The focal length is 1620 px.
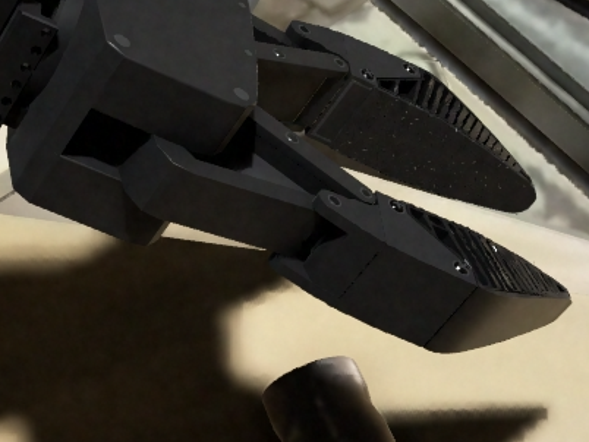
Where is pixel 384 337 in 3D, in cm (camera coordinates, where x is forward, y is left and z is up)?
(56.5, -3.1, -4.0)

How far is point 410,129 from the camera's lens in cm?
50.5

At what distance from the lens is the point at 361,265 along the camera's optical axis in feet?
1.433

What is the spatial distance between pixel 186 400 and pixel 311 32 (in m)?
0.143

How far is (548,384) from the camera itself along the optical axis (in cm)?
54.6

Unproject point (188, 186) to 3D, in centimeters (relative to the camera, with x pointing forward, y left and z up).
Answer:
(41.5, 2.7, 0.9)

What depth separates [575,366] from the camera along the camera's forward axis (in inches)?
21.57

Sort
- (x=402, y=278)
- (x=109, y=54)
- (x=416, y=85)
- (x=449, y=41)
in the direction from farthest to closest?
(x=449, y=41)
(x=416, y=85)
(x=402, y=278)
(x=109, y=54)

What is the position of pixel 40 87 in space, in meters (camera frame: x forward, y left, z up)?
(0.424, 0.067, 0.035)

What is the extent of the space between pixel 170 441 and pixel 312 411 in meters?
0.059

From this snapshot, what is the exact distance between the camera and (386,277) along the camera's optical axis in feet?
1.439

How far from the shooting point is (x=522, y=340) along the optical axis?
21.91 inches

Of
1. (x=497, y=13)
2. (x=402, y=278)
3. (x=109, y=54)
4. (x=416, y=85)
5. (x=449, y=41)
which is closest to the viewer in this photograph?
(x=109, y=54)

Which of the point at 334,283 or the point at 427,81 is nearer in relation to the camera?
the point at 334,283

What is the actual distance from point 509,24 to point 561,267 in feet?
0.462

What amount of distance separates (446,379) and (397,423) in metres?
0.023

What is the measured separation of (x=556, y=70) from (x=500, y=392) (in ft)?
0.586

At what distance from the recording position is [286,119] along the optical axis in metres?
0.496

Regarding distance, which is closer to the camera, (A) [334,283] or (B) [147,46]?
(B) [147,46]

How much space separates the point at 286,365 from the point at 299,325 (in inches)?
0.64

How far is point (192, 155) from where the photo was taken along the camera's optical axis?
1.399 ft

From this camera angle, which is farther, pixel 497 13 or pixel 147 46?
pixel 497 13

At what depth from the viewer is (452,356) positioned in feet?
1.827
